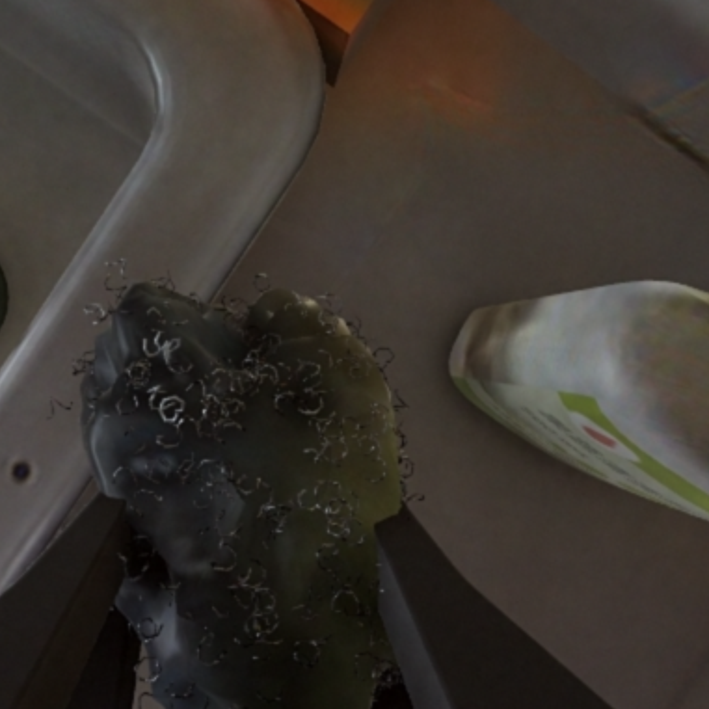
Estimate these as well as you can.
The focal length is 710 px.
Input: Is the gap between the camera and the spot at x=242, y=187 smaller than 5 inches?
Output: No.
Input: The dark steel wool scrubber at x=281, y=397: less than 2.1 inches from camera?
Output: No.
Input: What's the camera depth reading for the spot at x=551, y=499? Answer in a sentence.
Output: Along the camera's viewing axis, the spot at x=551, y=499 is 11.8 inches out.
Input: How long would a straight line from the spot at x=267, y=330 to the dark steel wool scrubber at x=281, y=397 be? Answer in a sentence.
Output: The segment joining the spot at x=267, y=330 and the dark steel wool scrubber at x=281, y=397 has a length of 0.6 inches.
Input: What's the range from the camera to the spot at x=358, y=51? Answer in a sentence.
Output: From where the picture was taken, the spot at x=358, y=51 is about 11.2 inches away.
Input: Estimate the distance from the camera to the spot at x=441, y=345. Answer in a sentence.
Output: Relative to the camera, the spot at x=441, y=345 sits at a depth of 11.5 inches.
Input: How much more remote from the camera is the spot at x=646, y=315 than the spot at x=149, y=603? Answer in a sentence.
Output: Relative to the camera, the spot at x=646, y=315 is deeper than the spot at x=149, y=603 by 2.9 inches.
